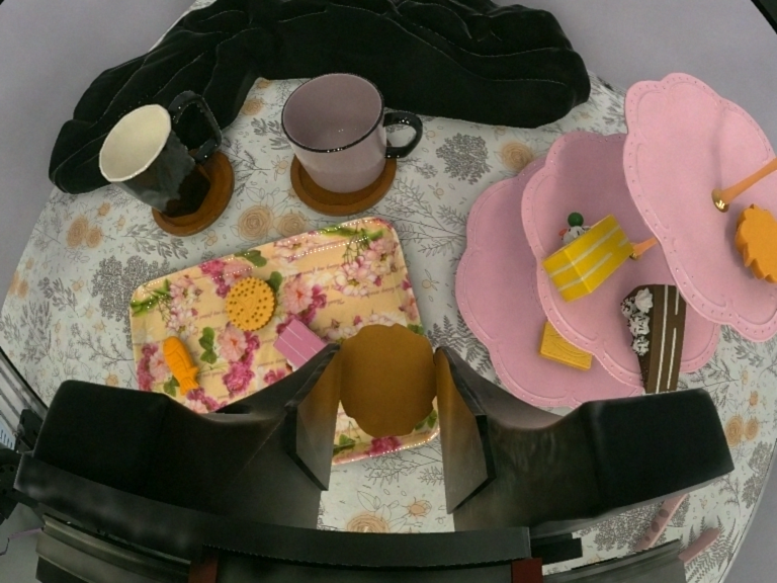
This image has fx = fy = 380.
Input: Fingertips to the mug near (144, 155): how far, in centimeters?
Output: 35.8
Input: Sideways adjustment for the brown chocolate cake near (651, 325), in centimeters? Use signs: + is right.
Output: 16.8
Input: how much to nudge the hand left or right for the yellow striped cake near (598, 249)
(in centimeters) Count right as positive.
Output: 13.2
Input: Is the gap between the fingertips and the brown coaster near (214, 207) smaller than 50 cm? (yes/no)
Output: yes
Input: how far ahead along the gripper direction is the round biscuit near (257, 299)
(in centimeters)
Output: 14.2
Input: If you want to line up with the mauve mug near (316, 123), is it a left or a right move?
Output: left
